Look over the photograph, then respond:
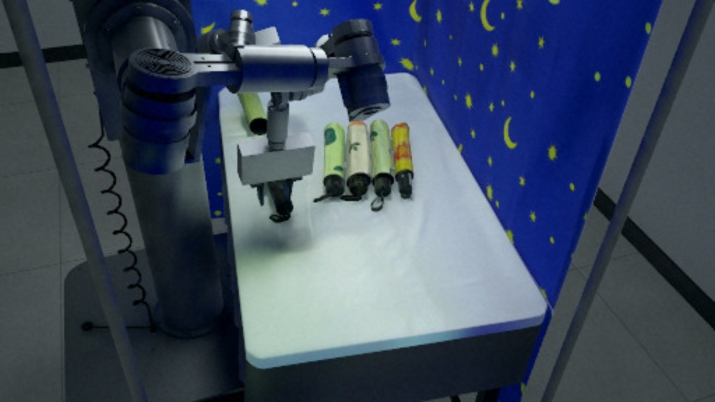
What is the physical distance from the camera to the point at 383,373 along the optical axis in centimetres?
127.5

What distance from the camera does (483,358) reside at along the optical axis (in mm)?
1317

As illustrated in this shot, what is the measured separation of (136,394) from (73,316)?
0.660 meters

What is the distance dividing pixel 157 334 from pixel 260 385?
492 millimetres

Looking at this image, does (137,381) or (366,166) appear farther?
(366,166)

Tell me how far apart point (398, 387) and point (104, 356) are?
727 mm

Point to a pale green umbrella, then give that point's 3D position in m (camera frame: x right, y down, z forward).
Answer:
(384, 180), at (0.064, -0.048, 1.514)

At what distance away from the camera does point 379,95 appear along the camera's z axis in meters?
0.977

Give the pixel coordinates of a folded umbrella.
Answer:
[333,187]

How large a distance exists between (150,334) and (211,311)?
0.163 metres

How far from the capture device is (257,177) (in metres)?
1.327

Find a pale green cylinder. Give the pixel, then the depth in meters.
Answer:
(383,136), 1.632 meters

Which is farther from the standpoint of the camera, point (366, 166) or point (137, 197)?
point (366, 166)

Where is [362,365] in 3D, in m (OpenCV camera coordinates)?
(0.009, 0.316, 1.242)

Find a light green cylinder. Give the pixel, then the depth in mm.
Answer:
[335, 159], 1546 mm

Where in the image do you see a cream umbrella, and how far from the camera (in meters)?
(355, 190), 1.506 meters

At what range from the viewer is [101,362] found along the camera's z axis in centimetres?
153.1

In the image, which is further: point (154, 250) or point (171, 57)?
point (154, 250)

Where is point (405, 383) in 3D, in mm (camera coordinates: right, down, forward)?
(98, 371, 1314)

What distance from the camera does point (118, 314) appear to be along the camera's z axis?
3.128 feet

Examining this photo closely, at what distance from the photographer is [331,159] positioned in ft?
5.065

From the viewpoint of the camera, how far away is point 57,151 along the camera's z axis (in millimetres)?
757

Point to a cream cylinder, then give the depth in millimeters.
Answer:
(358, 145), 1595 millimeters
